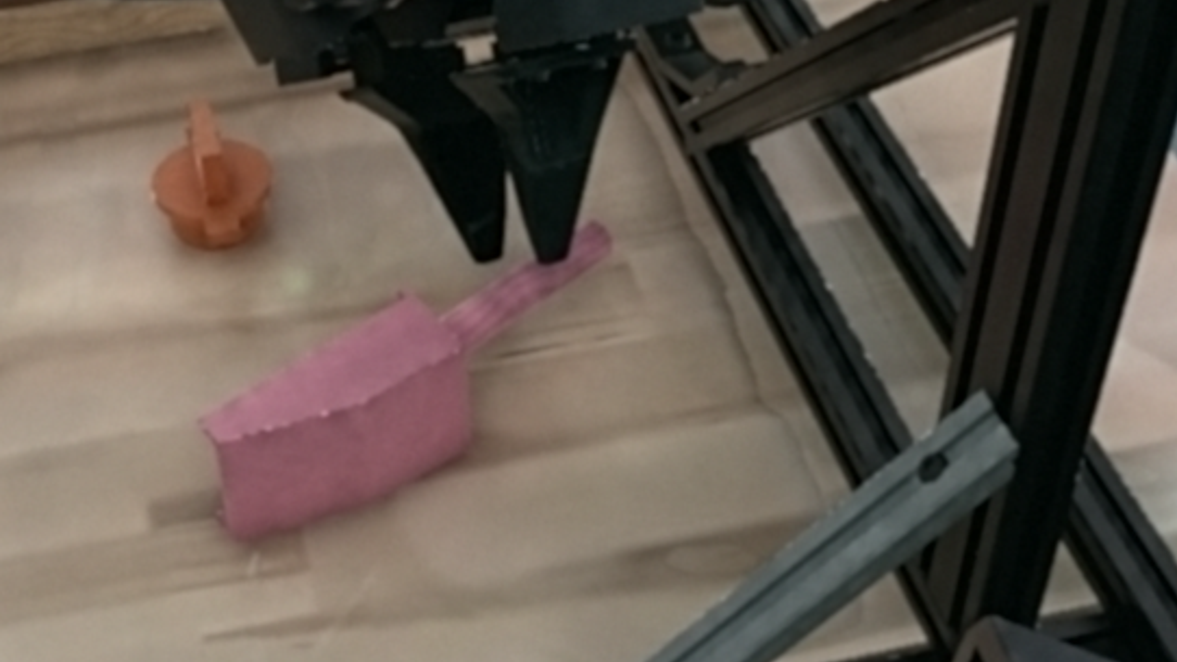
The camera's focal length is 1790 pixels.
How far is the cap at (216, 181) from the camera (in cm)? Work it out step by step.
Real size ≈ 4.5 cm
Endpoints: (186, 244), (236, 141)
Size in the image = √((236 - 186)² + (244 - 141)²) = 114 px
Depth = focal length × real size / size in the image = 1790 × 4.5 / 114 = 70.7 cm
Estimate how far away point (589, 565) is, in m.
0.556
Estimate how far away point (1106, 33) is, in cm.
36.9
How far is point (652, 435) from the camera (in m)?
0.596
